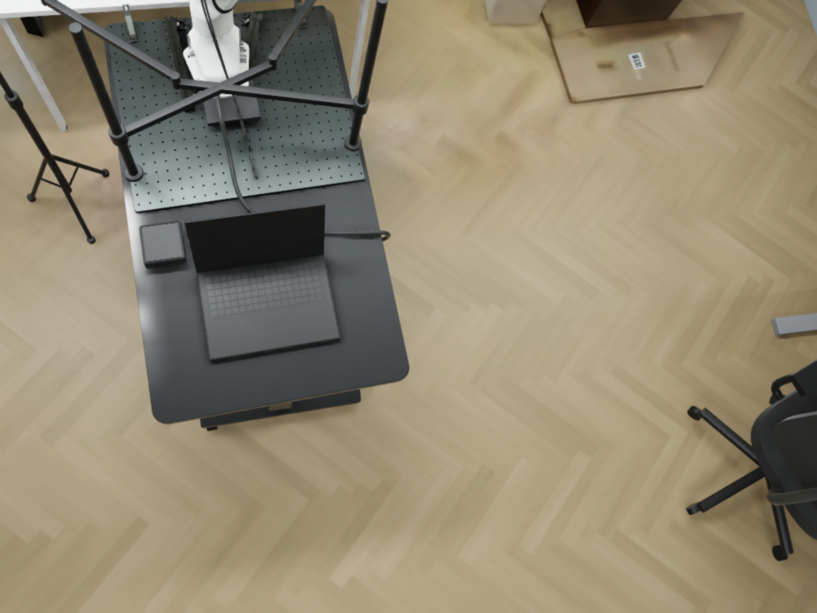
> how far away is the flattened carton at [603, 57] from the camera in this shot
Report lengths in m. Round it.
3.4m or so.
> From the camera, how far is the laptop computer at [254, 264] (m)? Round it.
About 2.1m from the camera.
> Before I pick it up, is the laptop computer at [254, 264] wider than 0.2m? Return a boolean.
True
